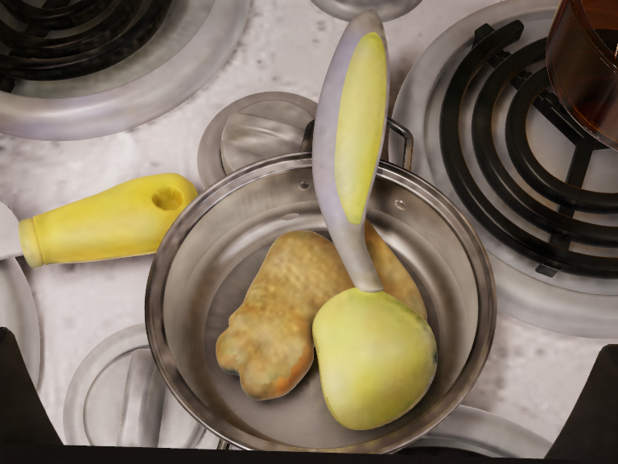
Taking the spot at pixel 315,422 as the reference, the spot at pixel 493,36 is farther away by 1.9 inches.
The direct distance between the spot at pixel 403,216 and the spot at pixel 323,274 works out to 1.4 inches.
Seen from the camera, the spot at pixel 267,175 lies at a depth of 8.9 inches.
